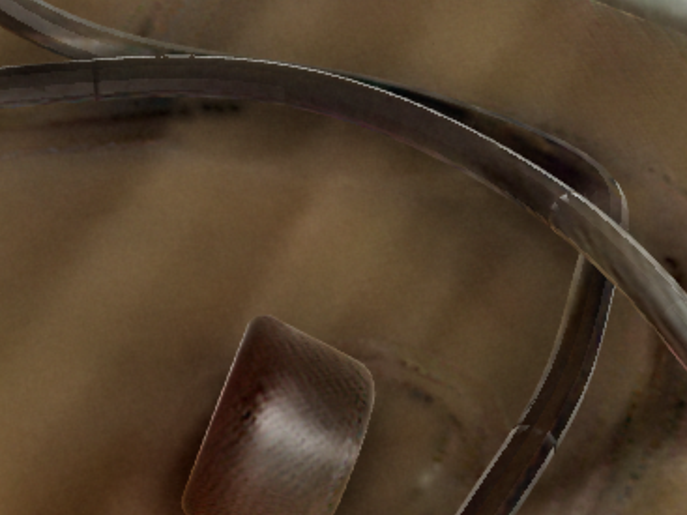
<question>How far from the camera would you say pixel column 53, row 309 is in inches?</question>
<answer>8.5</answer>
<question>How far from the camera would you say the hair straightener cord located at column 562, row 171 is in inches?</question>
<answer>9.1</answer>
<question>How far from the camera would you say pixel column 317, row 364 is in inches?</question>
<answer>7.4</answer>
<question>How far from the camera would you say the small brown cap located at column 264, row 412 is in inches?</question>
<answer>7.2</answer>
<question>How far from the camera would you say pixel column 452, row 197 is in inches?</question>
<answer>9.3</answer>
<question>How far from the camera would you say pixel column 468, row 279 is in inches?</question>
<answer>9.0</answer>
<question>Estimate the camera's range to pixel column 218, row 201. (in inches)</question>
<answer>9.1</answer>
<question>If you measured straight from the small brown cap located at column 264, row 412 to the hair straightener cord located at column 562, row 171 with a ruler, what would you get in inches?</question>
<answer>2.7</answer>
